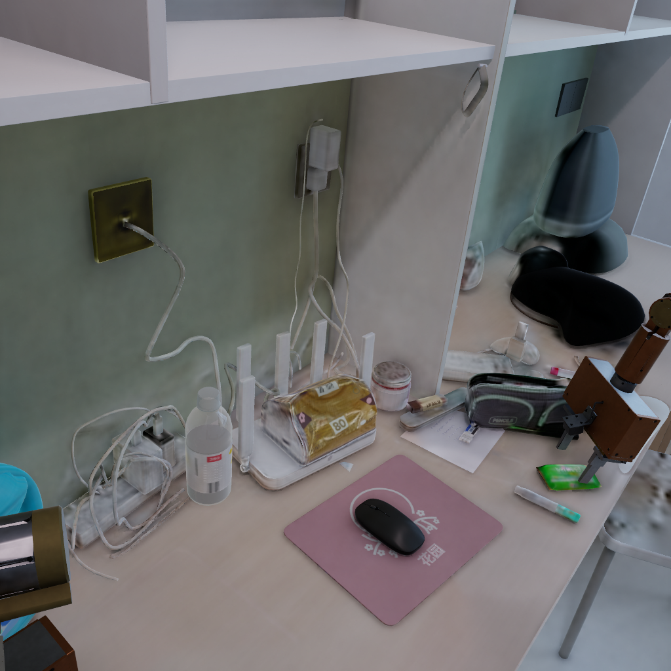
### Quick sanity check: the black wireless mouse @ column 376, row 519 more than 70 cm out from the camera?
Yep

### From the viewpoint of this shot, is the point at column 450, row 414 under 220 cm away?
Yep

### Need depth of the white paper @ column 451, row 428 from the camera.
The depth is 120.3 cm.

### Length of the straight line joining the point at column 403, row 391 and the white paper @ column 451, row 428?
roughly 10.9 cm

### How much distance separates the camera from the dark blue tapered block @ column 584, row 195?
173.0 cm.

### What's the camera depth reading for the point at column 281, row 40?
Roughly 78.9 cm from the viewpoint.

